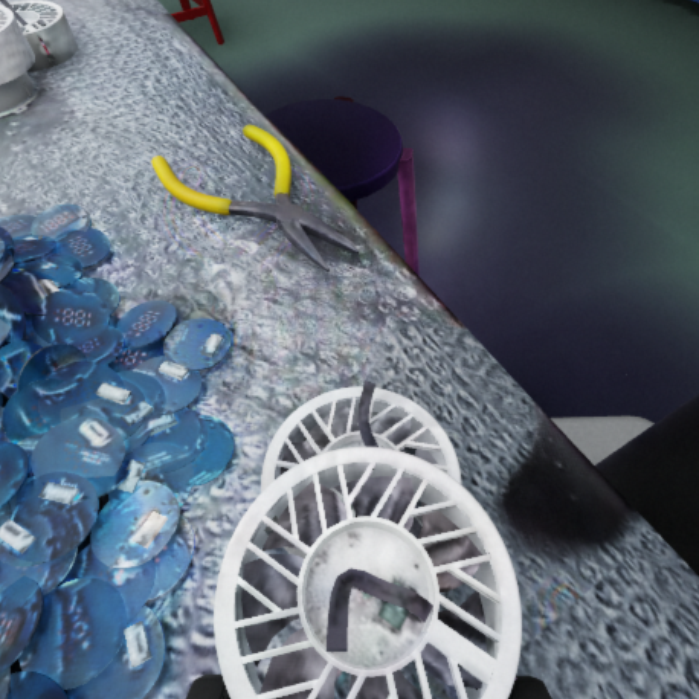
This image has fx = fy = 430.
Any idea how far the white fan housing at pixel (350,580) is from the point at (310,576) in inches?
approx 0.6 inches
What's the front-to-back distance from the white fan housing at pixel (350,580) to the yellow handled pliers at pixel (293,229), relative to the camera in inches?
6.3 inches behind.
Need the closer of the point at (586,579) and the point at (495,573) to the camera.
Should be the point at (495,573).
